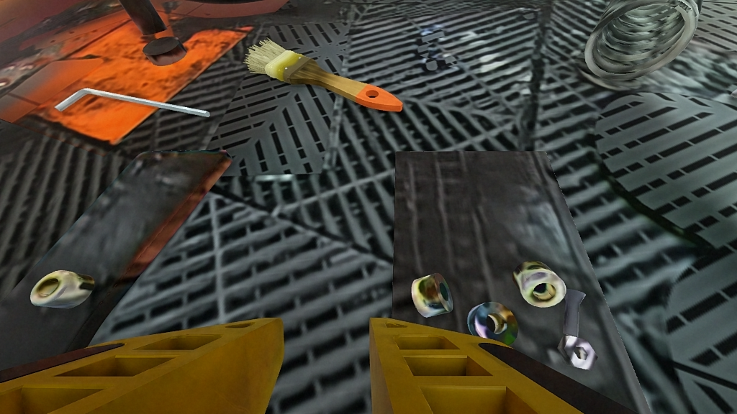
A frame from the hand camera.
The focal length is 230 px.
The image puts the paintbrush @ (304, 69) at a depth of 22.8cm.
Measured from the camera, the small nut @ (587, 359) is 10.3cm away.
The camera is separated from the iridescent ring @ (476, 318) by 10.6cm.
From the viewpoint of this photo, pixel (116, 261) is 14.0cm away.
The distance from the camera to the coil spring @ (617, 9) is 17.5cm.
